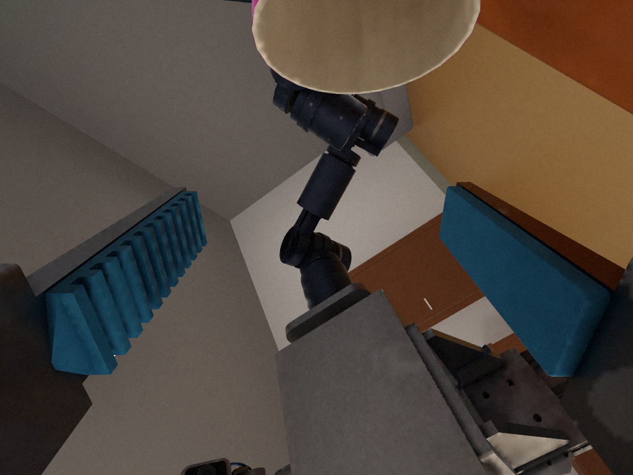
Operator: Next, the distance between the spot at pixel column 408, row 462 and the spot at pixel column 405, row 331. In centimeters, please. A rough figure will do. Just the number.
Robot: 14
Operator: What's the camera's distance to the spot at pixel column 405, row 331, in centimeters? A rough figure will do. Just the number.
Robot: 40
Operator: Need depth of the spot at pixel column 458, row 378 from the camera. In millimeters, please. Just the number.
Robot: 416
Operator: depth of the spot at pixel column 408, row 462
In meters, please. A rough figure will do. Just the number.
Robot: 0.31
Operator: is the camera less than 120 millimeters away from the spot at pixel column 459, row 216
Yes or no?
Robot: yes
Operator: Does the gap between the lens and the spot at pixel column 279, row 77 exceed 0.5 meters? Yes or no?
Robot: no
